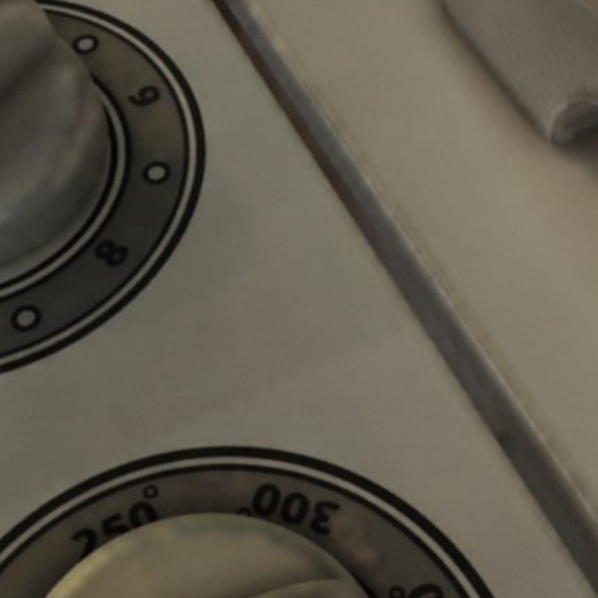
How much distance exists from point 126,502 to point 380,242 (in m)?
0.185

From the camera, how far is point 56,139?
0.443ft

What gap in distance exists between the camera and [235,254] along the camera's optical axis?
0.444ft

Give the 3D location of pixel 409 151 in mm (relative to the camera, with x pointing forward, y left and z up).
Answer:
(140, -13, 17)

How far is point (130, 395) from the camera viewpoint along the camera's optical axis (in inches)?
4.99

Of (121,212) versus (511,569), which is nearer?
(511,569)

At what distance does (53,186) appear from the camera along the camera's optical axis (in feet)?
0.438

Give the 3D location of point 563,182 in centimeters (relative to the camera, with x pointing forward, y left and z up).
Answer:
(13.6, -3.0, 1.3)

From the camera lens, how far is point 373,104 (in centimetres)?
14.4

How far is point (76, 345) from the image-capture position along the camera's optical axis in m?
0.130

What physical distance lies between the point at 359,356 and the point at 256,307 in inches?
0.51

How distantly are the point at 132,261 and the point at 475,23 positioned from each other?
0.050m

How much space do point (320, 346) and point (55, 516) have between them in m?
0.033

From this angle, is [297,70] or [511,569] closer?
[511,569]

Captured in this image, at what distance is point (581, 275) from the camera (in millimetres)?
129

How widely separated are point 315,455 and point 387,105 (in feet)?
0.152

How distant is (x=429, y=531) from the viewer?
0.381 feet

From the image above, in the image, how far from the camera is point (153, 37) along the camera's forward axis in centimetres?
15.4

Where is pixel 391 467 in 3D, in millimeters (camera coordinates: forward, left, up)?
(120, -9, -17)

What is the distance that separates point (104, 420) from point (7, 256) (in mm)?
24

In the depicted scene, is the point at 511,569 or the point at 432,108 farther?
the point at 432,108
